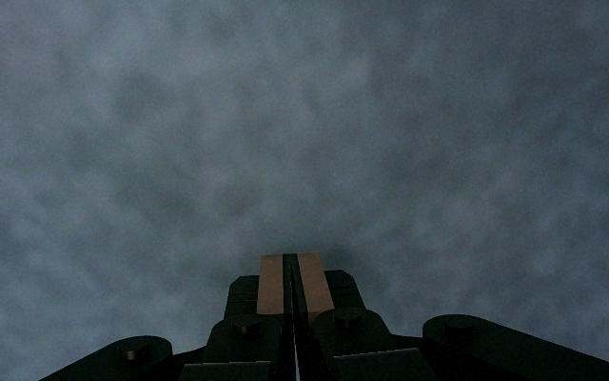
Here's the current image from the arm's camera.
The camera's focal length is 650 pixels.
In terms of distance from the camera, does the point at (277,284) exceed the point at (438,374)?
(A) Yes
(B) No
(A)
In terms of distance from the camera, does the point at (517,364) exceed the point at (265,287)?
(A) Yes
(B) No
(B)
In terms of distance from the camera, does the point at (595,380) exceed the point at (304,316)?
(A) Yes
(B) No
(B)
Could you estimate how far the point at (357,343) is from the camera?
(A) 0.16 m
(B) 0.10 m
(B)
